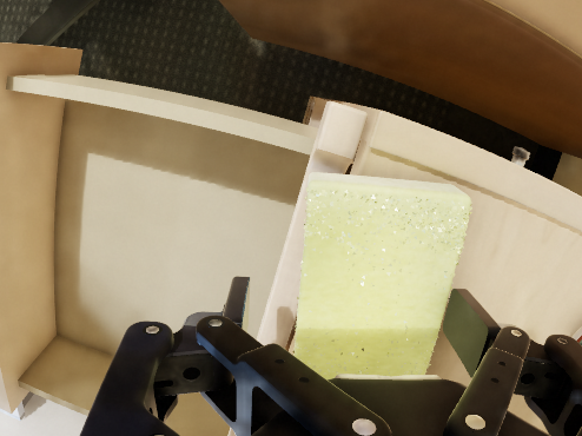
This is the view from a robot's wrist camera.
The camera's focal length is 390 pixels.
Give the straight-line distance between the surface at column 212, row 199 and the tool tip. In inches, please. Around 8.9 inches to the surface at column 212, row 199.
